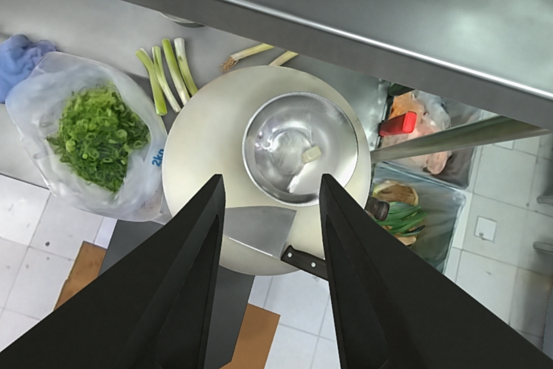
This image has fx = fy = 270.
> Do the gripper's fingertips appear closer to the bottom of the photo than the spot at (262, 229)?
No.
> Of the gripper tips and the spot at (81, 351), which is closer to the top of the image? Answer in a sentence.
The gripper tips are nearer the top of the image than the spot at (81, 351).
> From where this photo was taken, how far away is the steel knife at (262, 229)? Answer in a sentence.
It's 0.456m away.
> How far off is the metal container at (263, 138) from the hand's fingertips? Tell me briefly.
0.367m.
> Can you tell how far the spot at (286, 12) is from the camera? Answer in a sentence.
I'd estimate 0.124m.
